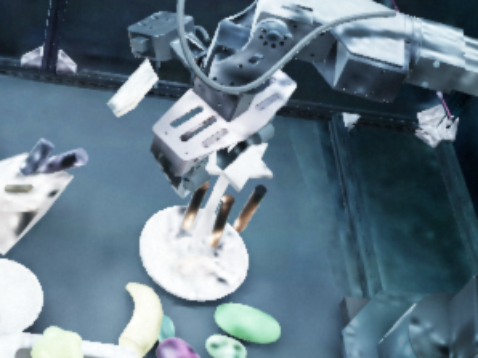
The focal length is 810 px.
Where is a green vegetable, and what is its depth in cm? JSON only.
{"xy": [268, 331], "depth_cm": 93.2}
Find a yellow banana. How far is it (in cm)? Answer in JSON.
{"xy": [140, 334], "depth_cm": 88.9}
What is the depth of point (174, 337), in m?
0.899
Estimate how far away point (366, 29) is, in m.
0.583
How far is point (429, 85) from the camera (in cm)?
60.0
